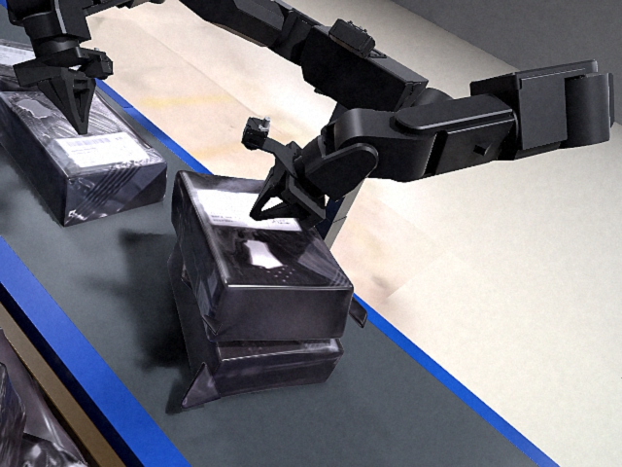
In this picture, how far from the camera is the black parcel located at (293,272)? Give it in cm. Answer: 70.4
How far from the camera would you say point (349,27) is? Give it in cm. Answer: 93.2
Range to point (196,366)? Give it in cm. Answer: 76.2
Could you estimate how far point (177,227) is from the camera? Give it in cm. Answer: 84.5
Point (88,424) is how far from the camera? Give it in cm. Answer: 69.0
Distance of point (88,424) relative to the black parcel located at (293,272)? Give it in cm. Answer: 36.5
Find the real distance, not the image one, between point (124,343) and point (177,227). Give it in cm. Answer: 21.3
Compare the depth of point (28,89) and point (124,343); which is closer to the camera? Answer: point (124,343)
